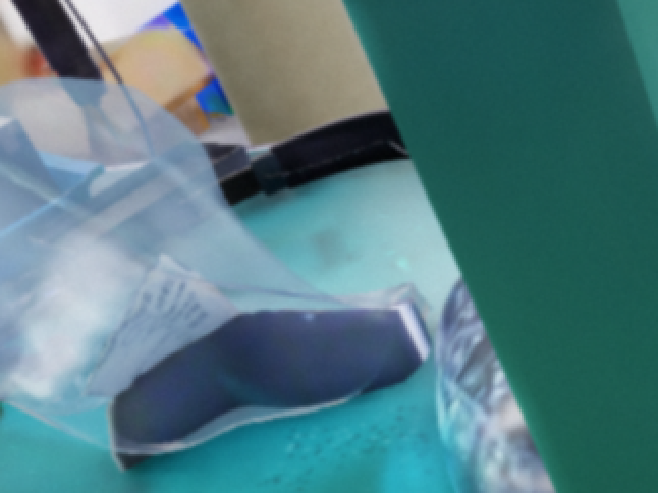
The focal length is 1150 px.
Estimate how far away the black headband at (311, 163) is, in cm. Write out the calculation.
True size ≈ 3.4 cm
Endpoints: (303, 132), (316, 181)
Apparent size = √((316 − 303)² + (181 − 132)²) = 51 px
Distance from the camera = focal length × true size ÷ apparent size = 1150 × 3.4 ÷ 51 = 76.7 cm
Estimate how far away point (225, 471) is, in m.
0.498
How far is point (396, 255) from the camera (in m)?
0.614
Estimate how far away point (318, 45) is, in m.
1.170
